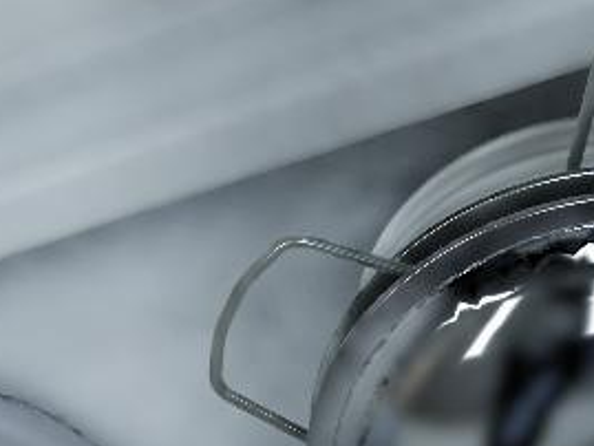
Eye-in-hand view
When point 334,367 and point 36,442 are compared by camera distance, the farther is point 36,442.
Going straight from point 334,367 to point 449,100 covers 4 cm.
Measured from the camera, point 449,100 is 16 cm away.
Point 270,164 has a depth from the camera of 17 cm.
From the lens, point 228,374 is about 22 cm away.
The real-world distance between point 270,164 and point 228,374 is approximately 7 cm.
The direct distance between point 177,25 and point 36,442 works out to 9 cm.
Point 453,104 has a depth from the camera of 16 cm.
